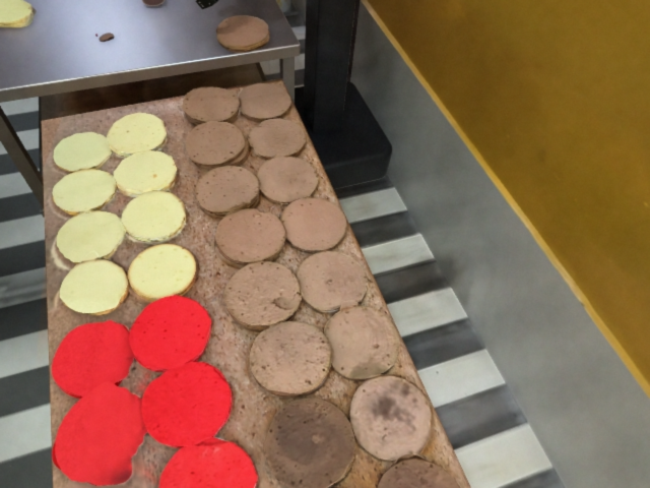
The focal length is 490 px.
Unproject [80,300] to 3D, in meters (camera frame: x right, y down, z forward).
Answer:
(-0.515, 0.119, 1.026)

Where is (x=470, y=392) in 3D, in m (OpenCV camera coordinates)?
(0.541, 0.552, 1.807)

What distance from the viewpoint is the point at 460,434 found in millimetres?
1715

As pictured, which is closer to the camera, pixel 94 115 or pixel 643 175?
pixel 643 175

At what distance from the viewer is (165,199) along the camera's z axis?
118.5cm

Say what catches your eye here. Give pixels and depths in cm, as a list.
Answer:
- red cake (187, 421): 88.5 cm
- brown cake (318, 439): 87.6 cm

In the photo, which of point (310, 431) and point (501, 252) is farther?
point (501, 252)

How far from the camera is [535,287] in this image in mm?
1531

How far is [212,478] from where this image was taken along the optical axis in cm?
83.2

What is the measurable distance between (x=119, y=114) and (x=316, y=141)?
97.6cm

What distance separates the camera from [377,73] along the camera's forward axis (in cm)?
228.9

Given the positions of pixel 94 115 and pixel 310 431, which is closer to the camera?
pixel 310 431

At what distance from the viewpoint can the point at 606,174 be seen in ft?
3.906

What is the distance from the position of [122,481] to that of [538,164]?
1293 millimetres

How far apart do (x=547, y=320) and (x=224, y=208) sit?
1.044m

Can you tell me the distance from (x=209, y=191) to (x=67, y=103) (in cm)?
119.4

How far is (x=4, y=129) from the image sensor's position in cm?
140.8

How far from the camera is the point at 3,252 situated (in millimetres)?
2057
